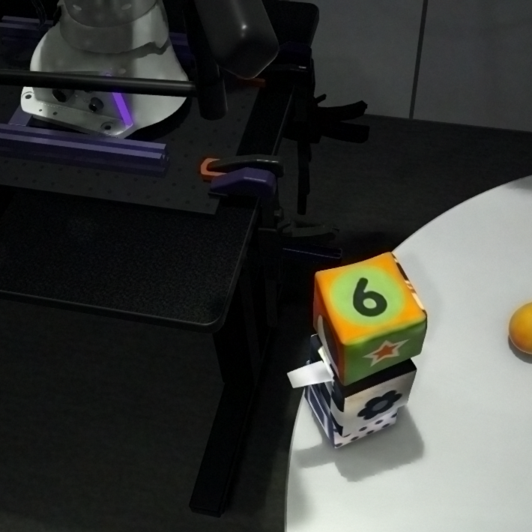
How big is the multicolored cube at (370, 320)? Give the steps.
True size ~ 10.1 cm
Opposite edges: (346, 265), (390, 366)
Size in the image = sqrt((390 - 346)**2 + (366 - 265)**2) = 110 px
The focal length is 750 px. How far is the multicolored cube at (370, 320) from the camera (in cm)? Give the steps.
Distance = focal length * true size / size in the image = 750 * 10.1 / 110 = 68.9 cm
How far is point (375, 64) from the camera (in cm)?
204.6
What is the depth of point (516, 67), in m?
1.955
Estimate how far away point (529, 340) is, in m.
0.847
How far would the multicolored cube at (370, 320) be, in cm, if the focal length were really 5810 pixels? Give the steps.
Distance = focal length * true size / size in the image = 5810 * 10.1 / 110 = 533.5 cm
